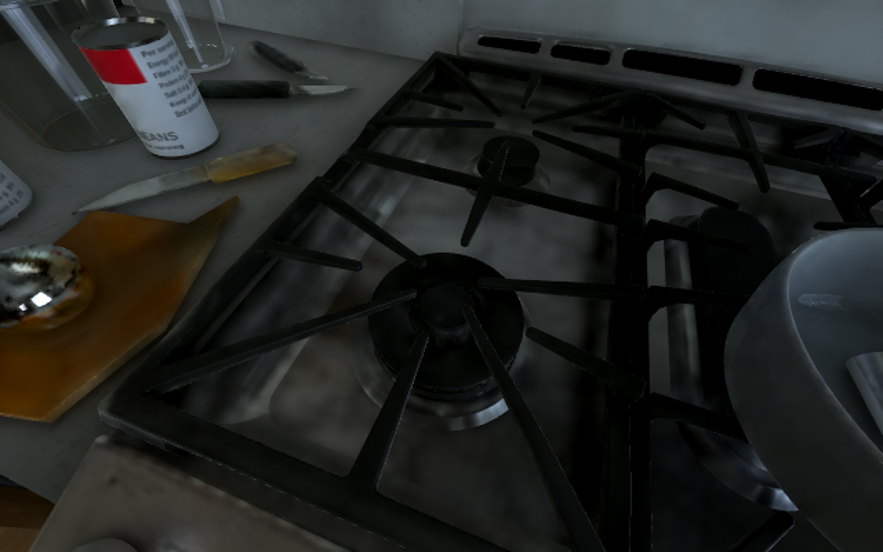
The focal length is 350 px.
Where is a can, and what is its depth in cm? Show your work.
Pixel: (131, 73)
Edge pixels: (118, 106), (184, 61)
Span in pixels = √((184 - 118)² + (106 - 61)²) = 80 px
Physical span ≈ 7.6 cm
Distance from the camera = focal length × physical span / span in pixels = 350 × 7.6 / 80 = 33.2 cm
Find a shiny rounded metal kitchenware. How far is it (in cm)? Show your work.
Pixel: (64, 291)
Edge pixels: (47, 244), (47, 329)
Span in pixels = 329 - 244 = 85 px
Physical span ≈ 5.8 cm
Distance from the camera = focal length × physical span / span in pixels = 350 × 5.8 / 85 = 23.9 cm
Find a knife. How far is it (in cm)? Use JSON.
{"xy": [289, 156], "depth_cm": 38.1}
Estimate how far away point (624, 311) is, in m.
0.26
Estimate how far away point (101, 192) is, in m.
0.35
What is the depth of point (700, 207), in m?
0.41
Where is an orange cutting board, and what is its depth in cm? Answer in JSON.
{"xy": [60, 367], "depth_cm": 23.1}
